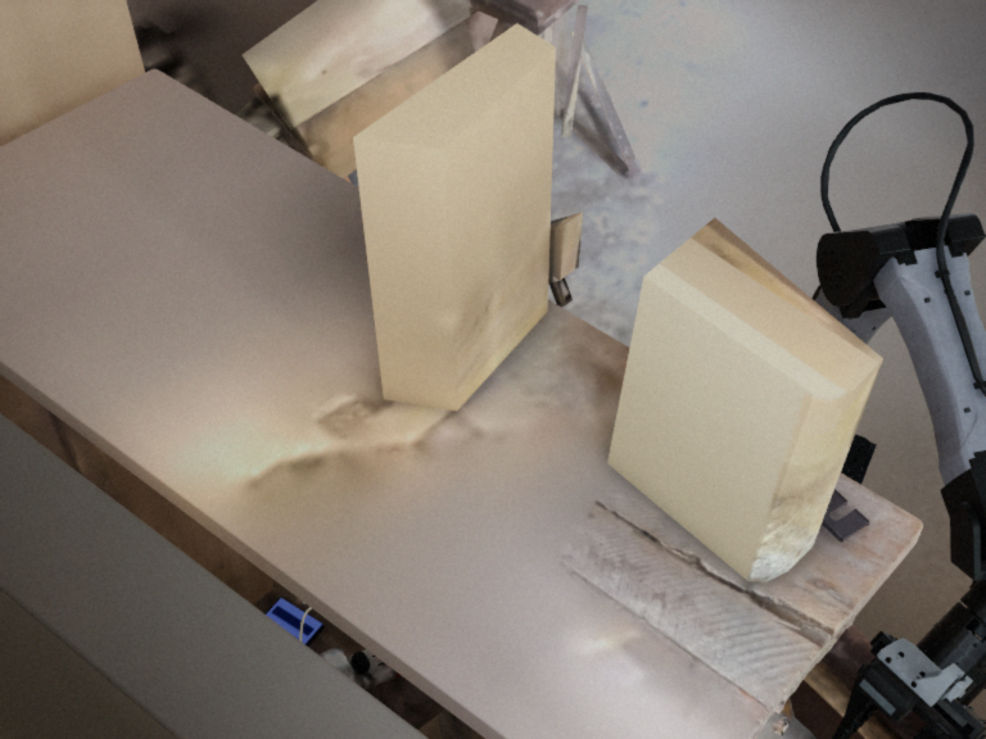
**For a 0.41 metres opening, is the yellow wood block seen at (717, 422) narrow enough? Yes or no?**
Yes.

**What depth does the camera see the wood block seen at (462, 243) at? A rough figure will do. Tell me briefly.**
Roughly 0.90 metres.

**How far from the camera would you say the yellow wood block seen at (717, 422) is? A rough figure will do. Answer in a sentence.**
It's about 0.85 metres away.

